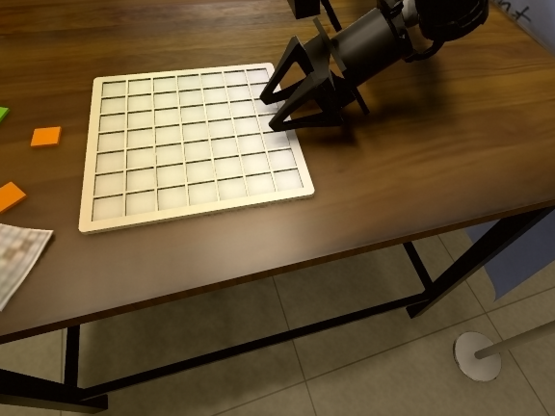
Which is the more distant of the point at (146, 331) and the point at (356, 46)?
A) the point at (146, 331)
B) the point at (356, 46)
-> A
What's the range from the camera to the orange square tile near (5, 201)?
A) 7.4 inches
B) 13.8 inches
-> B
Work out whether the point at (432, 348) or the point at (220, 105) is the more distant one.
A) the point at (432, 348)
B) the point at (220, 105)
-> A
